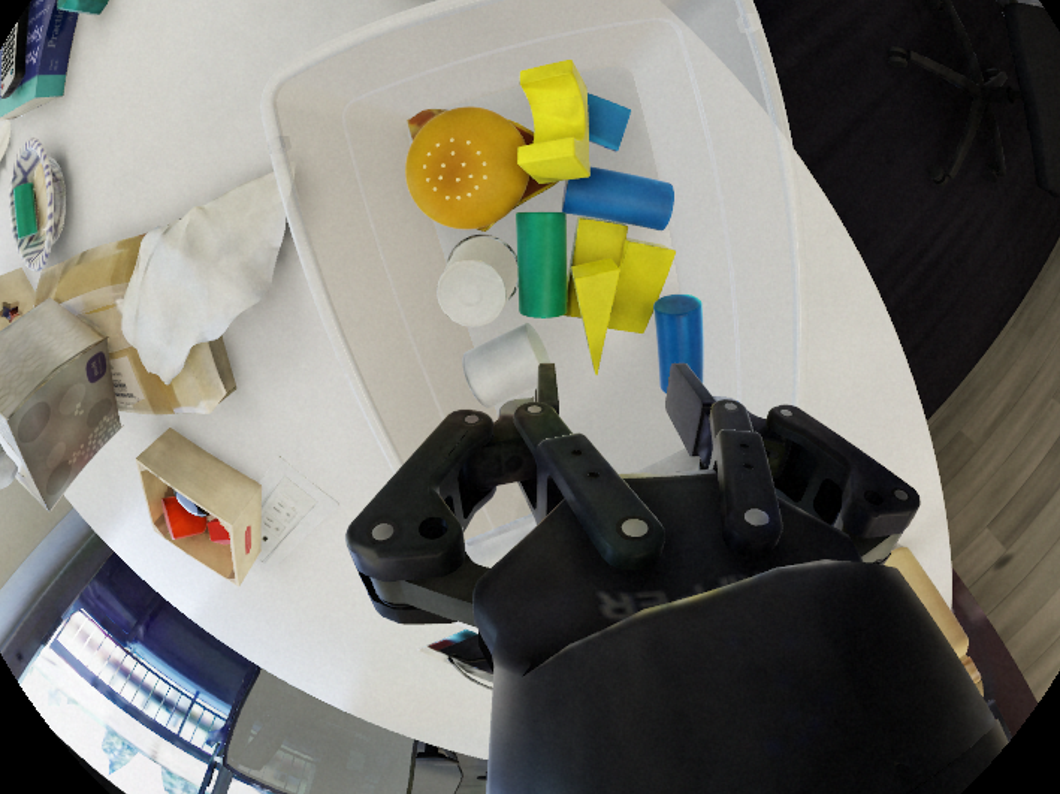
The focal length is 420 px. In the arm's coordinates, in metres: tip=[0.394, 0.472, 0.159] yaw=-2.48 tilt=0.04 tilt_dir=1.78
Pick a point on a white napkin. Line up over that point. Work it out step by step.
White napkin: at (181, 313)
Going straight down, the gripper lands at: (593, 327)
Error right in the picture ≈ -0.280 m
Error up in the picture ≈ 0.014 m
Picture right, in the arm's axes = (cos(yaw), sin(yaw)) = (cos(-2.48), sin(-2.48)) = (-0.789, -0.614)
Picture up, in the arm's axes = (-sin(yaw), cos(yaw)) = (0.614, -0.789)
Move = error right * picture right + error up * picture up = -0.280 * (-0.789, -0.614) + 0.014 * (0.614, -0.789) = (0.230, 0.161) m
Goal = tip + move = (0.394, 0.472) + (0.230, 0.161) = (0.624, 0.633) m
Length of the move = sqrt(0.230^2 + 0.161^2) = 0.281 m
Lined up to begin with (within 0.02 m)? 0.281 >= 0.02, so no
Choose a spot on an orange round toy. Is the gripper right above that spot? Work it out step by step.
Orange round toy: at (455, 150)
Going straight down, the gripper lands at: (593, 327)
Error right in the picture ≈ -0.076 m
Error up in the picture ≈ 0.096 m
Picture right, in the arm's axes = (cos(yaw), sin(yaw)) = (cos(-2.48), sin(-2.48)) = (-0.789, -0.614)
Picture up, in the arm's axes = (-sin(yaw), cos(yaw)) = (0.614, -0.789)
Move = error right * picture right + error up * picture up = -0.076 * (-0.789, -0.614) + 0.096 * (0.614, -0.789) = (0.119, -0.029) m
Goal = tip + move = (0.394, 0.472) + (0.119, -0.029) = (0.513, 0.443) m
Length of the move = sqrt(0.119^2 + (-0.029)^2) = 0.122 m
Lined up (within 0.02 m)? 0.122 >= 0.02, so no
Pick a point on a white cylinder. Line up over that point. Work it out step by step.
White cylinder: at (492, 265)
Going straight down, the gripper lands at: (593, 327)
Error right in the picture ≈ -0.056 m
Error up in the picture ≈ 0.034 m
Picture right, in the arm's axes = (cos(yaw), sin(yaw)) = (cos(-2.48), sin(-2.48)) = (-0.789, -0.614)
Picture up, in the arm's axes = (-sin(yaw), cos(yaw)) = (0.614, -0.789)
Move = error right * picture right + error up * picture up = -0.056 * (-0.789, -0.614) + 0.034 * (0.614, -0.789) = (0.065, 0.008) m
Goal = tip + move = (0.394, 0.472) + (0.065, 0.008) = (0.459, 0.480) m
Length of the move = sqrt(0.065^2 + 0.008^2) = 0.065 m
Lined up to begin with (within 0.02 m)? 0.065 >= 0.02, so no
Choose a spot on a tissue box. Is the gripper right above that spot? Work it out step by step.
Tissue box: at (74, 374)
Going straight down, the gripper lands at: (593, 327)
Error right in the picture ≈ -0.408 m
Error up in the picture ≈ -0.018 m
Picture right, in the arm's axes = (cos(yaw), sin(yaw)) = (cos(-2.48), sin(-2.48)) = (-0.789, -0.614)
Picture up, in the arm's axes = (-sin(yaw), cos(yaw)) = (0.614, -0.789)
Move = error right * picture right + error up * picture up = -0.408 * (-0.789, -0.614) + (-0.018) * (0.614, -0.789) = (0.311, 0.265) m
Goal = tip + move = (0.394, 0.472) + (0.311, 0.265) = (0.705, 0.737) m
Length of the move = sqrt(0.311^2 + 0.265^2) = 0.409 m
Lined up (within 0.02 m)? 0.409 >= 0.02, so no
